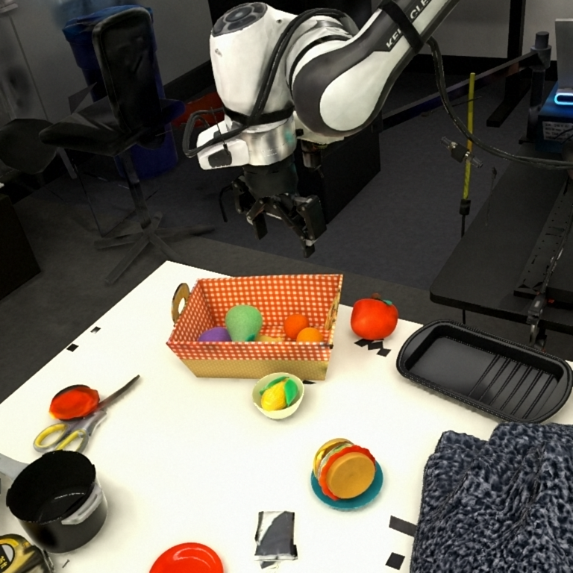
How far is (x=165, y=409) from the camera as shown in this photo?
1.069 meters

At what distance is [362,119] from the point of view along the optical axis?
734 mm

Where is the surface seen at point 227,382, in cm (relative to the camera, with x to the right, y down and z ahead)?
(-9.9, 16.0, 110.0)

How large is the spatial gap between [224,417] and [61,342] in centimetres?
168.1

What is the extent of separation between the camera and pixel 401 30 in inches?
27.19

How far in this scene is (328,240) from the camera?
9.385 ft

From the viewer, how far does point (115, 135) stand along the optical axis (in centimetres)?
244.5

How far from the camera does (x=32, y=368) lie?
7.972ft

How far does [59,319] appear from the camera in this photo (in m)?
2.658

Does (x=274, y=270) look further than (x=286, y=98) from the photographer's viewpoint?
Yes

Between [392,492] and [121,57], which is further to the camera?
[121,57]

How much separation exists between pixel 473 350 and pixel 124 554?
2.006 ft

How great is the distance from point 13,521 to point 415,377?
0.618 m

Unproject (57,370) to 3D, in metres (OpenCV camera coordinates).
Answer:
(-0.410, 0.151, 1.184)

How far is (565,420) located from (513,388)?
0.286 feet

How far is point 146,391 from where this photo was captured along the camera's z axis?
110.9 centimetres
